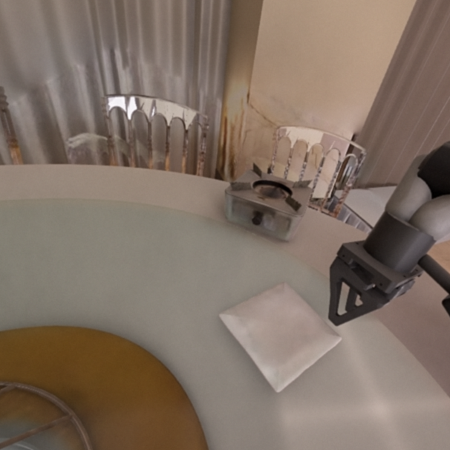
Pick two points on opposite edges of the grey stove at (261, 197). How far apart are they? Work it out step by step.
Actual size ≈ 17.3 cm
Opposite edges: (228, 186), (305, 212)
Apparent size = √((305 − 228)² + (212 − 186)²) = 81 px
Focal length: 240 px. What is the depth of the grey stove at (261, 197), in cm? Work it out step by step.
Distance from the camera = focal length × actual size ÷ apparent size = 240 × 17.3 ÷ 81 = 51.3 cm
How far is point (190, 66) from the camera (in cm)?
155.5
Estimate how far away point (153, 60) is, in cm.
143.6
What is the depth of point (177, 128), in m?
1.695
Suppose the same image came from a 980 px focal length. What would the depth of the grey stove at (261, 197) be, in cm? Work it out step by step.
Distance from the camera = focal length × actual size ÷ apparent size = 980 × 17.3 ÷ 81 = 209.3 cm
